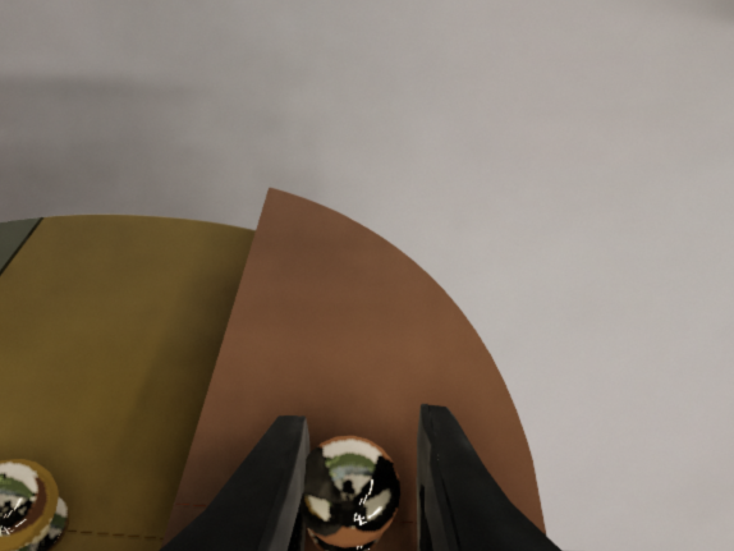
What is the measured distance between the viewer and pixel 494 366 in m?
0.132

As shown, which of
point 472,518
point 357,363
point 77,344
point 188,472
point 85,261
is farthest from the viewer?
point 85,261

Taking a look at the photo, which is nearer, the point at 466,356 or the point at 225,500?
the point at 225,500

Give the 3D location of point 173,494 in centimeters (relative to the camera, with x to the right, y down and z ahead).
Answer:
(-4.8, 5.4, 12.6)

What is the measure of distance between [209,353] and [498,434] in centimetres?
8.7

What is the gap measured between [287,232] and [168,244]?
0.176 feet

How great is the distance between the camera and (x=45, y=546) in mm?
115

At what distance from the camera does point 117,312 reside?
16.5 centimetres

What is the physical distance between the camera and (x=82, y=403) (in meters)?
0.142

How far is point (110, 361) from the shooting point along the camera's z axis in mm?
152

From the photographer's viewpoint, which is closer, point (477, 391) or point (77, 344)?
point (477, 391)

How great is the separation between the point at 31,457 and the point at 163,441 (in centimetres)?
3.2

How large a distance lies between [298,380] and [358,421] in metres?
0.018

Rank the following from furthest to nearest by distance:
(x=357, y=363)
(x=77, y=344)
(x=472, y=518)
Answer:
(x=77, y=344), (x=357, y=363), (x=472, y=518)

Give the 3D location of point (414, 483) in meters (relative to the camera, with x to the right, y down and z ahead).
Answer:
(0.010, 0.044, 0.109)

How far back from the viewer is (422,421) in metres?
0.091

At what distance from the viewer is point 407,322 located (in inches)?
5.53

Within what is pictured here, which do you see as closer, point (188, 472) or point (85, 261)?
point (188, 472)

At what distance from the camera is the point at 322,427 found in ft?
0.384

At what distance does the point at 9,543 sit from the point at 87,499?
0.86 inches

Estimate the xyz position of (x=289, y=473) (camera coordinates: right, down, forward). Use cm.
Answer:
(-1.1, 2.8, 7.4)

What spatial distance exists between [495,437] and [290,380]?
4.9 cm

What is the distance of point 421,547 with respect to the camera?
0.284ft
